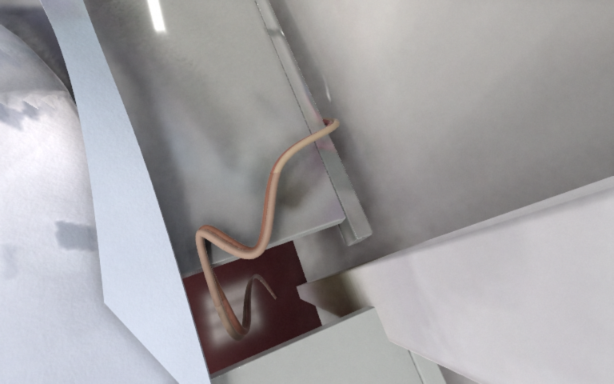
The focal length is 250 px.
Query: how much further is point (105,318) than point (455,274) from the cam
Result: Just about 4.5 centimetres.
Query: From where this photo was taken, how far away is point (373,333)?
Result: Close to 13.1 centimetres.
Query: How far away does point (361,81) sit from the point where this was shot?
Result: It's roughly 15.4 centimetres from the lens.
Query: Looking at this photo, would you say point (462,311) is nearer to the camera than point (43,334)? Yes or no?
Result: yes
Query: Depth to point (540,181), please.
Result: It's roughly 7.6 centimetres from the lens.
Query: What's the 3D distance point (105,318) to point (455,274)?
Result: I'd say 14.1 centimetres.
